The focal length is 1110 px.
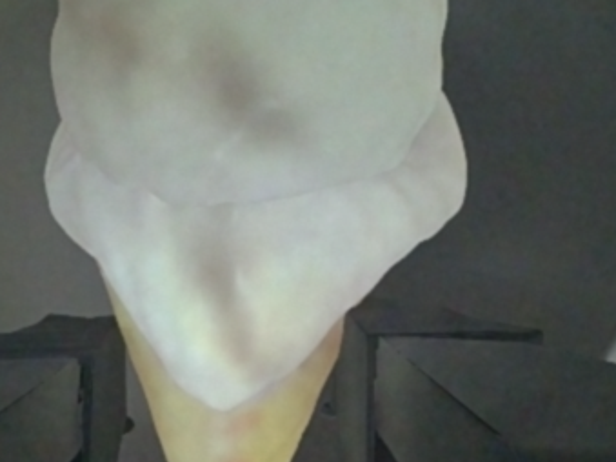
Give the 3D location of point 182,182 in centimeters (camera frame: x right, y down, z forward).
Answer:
(-1.1, -0.4, 9.5)

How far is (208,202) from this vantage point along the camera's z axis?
0.096 m

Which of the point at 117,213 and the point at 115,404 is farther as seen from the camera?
the point at 115,404

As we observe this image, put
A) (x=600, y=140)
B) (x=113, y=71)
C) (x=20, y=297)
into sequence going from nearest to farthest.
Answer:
(x=113, y=71), (x=600, y=140), (x=20, y=297)

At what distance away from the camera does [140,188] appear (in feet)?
0.318

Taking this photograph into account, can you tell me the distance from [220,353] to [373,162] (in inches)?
0.88

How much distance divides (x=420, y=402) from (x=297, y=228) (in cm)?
2.2

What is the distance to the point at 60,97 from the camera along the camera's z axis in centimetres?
9.8

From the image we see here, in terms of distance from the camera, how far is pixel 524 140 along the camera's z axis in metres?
0.197

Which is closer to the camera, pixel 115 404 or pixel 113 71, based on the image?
pixel 113 71

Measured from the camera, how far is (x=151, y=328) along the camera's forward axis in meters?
0.103

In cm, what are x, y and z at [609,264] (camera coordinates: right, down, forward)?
(4.3, 0.5, 15.9)

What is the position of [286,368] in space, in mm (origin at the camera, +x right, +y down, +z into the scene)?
(-2, 13, 105)

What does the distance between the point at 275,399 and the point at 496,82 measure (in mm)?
110

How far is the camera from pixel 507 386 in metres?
0.074

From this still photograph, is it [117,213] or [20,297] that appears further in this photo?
[20,297]

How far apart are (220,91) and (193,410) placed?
0.043 m

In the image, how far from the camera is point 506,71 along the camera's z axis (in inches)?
8.17

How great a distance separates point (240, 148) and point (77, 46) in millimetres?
17

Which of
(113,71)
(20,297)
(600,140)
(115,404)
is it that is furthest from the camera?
(20,297)

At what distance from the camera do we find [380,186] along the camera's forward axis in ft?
0.327

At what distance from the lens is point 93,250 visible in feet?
0.343
